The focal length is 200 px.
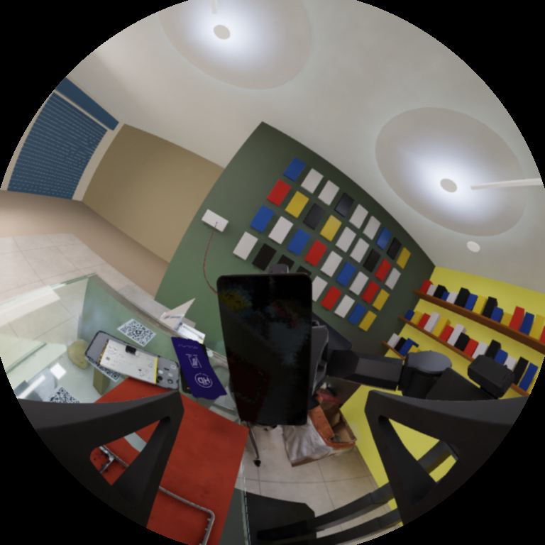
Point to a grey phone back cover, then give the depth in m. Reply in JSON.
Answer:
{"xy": [168, 378], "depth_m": 0.261}

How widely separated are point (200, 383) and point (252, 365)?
0.216 metres

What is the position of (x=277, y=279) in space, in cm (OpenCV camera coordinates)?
(0.3, 0.5, 14.1)

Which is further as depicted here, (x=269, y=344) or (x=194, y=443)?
(x=194, y=443)

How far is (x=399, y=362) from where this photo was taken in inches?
15.16

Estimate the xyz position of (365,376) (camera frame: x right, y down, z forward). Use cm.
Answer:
(23.7, 26.4, 41.2)

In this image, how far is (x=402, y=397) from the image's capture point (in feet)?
0.178

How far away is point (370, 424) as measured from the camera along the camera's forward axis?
0.217 ft

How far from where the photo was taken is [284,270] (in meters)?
0.234

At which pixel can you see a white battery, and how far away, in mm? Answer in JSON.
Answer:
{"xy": [122, 362], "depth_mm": 218}

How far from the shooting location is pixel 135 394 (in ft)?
0.632

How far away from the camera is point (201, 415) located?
0.232m

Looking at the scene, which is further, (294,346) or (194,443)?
(194,443)

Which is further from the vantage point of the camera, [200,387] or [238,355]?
[200,387]

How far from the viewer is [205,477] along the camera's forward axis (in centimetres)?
13.4

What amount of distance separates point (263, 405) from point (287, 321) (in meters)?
0.097

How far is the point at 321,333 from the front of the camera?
0.687 feet

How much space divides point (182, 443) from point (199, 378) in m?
0.145

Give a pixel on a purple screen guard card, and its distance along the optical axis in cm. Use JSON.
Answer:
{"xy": [199, 383], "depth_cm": 29.5}

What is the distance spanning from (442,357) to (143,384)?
0.640 meters
